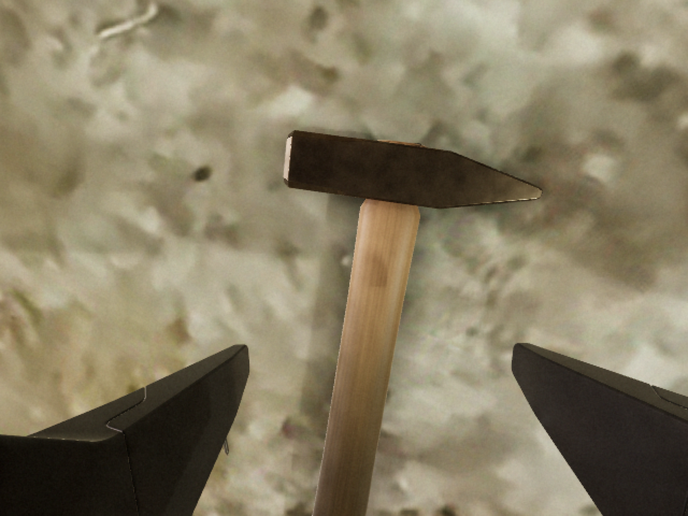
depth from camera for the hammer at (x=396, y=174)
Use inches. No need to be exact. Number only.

5

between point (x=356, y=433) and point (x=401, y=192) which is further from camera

point (x=356, y=433)

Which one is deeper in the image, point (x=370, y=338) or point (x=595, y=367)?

point (x=370, y=338)

